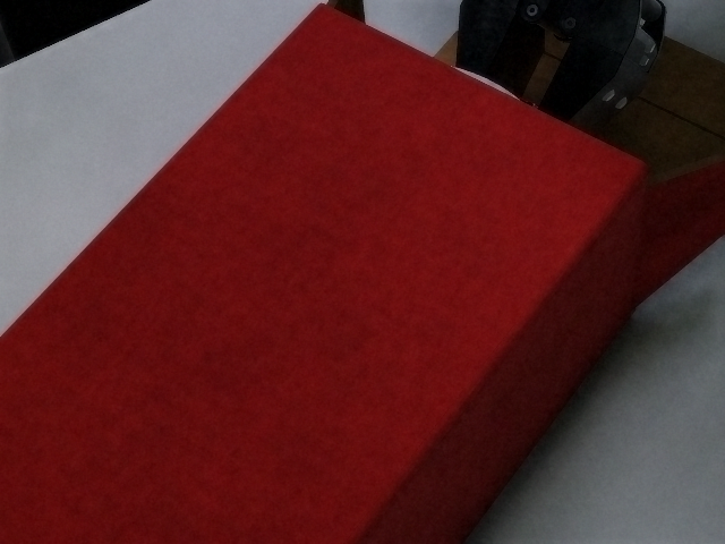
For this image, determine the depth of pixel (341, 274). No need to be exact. 36 centimeters
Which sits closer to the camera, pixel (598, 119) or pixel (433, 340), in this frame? Pixel (433, 340)
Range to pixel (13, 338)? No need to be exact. 36 centimeters
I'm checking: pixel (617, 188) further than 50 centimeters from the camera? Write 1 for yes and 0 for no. 0
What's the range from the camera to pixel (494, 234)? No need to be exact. 37 centimeters
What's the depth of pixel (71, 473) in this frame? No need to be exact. 34 centimeters
